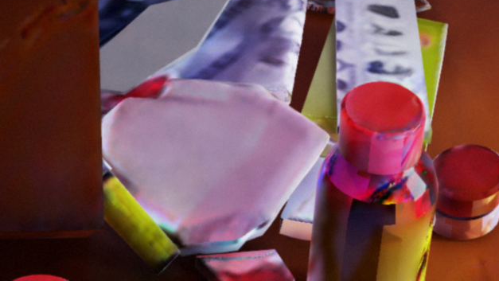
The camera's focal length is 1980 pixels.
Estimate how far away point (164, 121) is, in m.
0.756
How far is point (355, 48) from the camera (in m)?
0.815
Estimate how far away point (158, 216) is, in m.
0.737
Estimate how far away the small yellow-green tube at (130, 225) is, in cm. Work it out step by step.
Real size ~ 1.3 cm
Edges: (119, 235), (146, 211)
Size in the image = sqrt((146 - 119)**2 + (235 - 211)**2) = 36 px
Distance = focal length * real size / size in the image = 1980 * 1.3 / 36 = 71.5 cm
